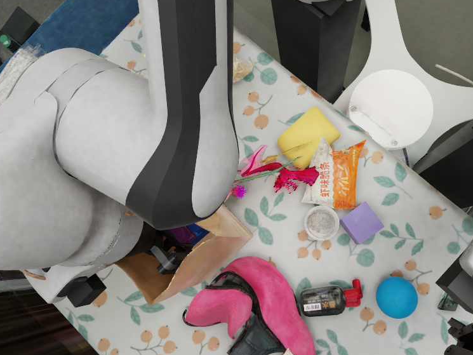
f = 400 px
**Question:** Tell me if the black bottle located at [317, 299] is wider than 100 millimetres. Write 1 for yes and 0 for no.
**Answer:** 0

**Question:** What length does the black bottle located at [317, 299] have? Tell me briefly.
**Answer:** Somewhere around 72 millimetres.

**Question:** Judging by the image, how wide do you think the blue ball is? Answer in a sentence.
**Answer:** I'd put it at 63 millimetres.

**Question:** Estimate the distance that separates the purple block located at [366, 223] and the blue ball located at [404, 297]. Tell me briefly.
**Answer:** roughly 124 millimetres

